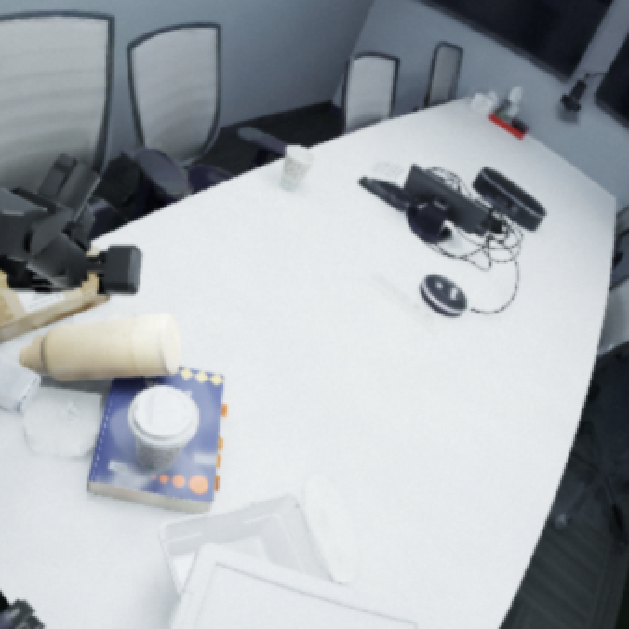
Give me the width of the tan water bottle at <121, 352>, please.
Roughly 0.087 m

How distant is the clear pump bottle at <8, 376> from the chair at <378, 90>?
Roughly 1.927 m

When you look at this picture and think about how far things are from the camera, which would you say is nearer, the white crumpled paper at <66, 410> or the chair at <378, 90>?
The white crumpled paper

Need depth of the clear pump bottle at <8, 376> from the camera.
Roughly 0.744 m

